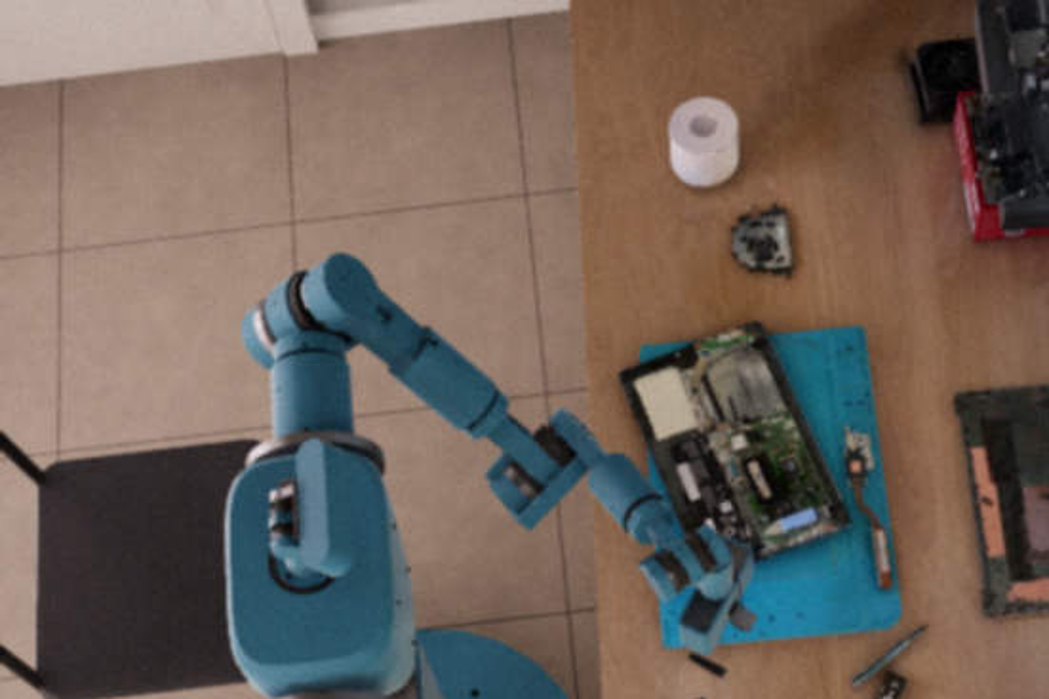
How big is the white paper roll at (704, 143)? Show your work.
Physical size ≈ 13.9 cm
Edges: (704, 97), (704, 186)
Size in the image = 186 − 97 = 89 px
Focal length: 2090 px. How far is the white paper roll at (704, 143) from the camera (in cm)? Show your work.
Distance from the camera = focal length × physical size / size in the image = 2090 × 13.9 / 89 = 326.4 cm
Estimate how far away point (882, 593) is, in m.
3.033
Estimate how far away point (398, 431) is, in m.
4.013
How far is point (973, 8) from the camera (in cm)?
344.4
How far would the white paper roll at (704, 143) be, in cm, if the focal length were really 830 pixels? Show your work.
Distance from the camera = focal length × physical size / size in the image = 830 × 13.9 / 89 = 129.6 cm
